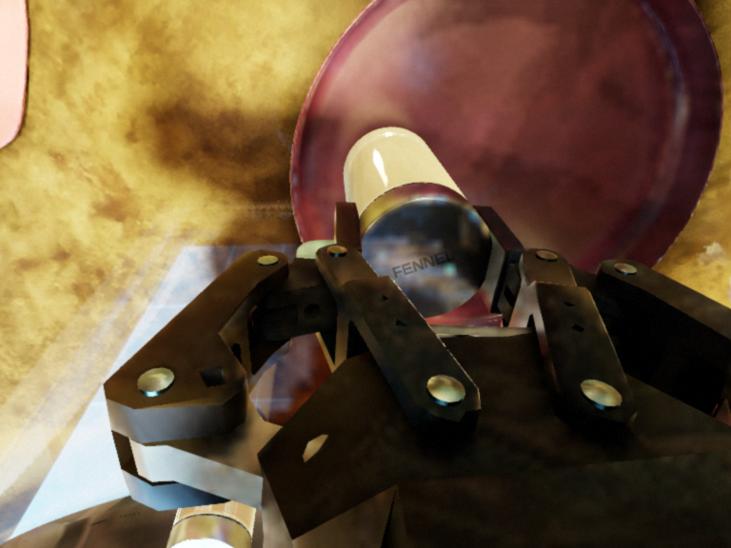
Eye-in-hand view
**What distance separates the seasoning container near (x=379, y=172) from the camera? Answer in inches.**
6.6 inches

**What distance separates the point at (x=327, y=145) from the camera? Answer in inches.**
8.9 inches

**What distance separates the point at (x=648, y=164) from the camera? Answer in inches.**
9.6 inches

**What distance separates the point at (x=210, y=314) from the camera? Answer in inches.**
3.7 inches

